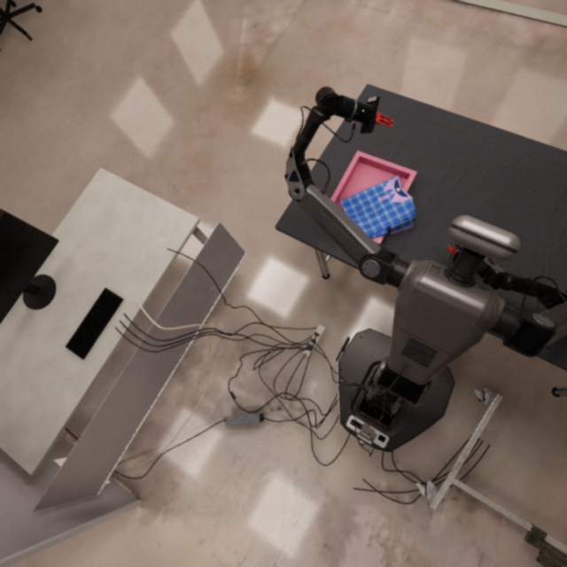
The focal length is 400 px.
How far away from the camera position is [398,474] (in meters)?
2.347

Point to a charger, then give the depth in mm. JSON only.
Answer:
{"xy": [239, 418], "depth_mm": 2509}

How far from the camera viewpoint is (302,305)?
8.992 ft

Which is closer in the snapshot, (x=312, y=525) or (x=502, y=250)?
(x=502, y=250)

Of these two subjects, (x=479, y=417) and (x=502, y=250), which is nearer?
(x=502, y=250)

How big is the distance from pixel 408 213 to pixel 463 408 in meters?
1.338

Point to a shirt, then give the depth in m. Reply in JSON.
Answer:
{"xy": [372, 210], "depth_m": 1.804}

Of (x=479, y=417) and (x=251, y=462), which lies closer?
(x=479, y=417)

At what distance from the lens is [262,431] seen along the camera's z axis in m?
2.557

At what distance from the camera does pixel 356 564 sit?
2.259 meters

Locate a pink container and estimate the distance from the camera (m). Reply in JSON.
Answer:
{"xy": [368, 167], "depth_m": 1.902}

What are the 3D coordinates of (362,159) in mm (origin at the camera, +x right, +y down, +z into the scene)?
(373, -581, 1889)

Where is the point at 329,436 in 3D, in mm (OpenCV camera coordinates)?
(281, 942, 2475)

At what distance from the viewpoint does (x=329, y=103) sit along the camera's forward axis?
46.21 inches

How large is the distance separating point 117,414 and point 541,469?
231.4cm

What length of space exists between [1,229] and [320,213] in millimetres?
1487

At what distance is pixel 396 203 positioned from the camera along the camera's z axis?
5.792 ft

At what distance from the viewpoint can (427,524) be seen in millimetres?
2250

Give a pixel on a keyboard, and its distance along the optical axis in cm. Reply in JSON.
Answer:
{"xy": [82, 339], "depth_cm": 205.6}

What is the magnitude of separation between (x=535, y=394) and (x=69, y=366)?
258.1cm

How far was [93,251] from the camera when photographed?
2.220 m
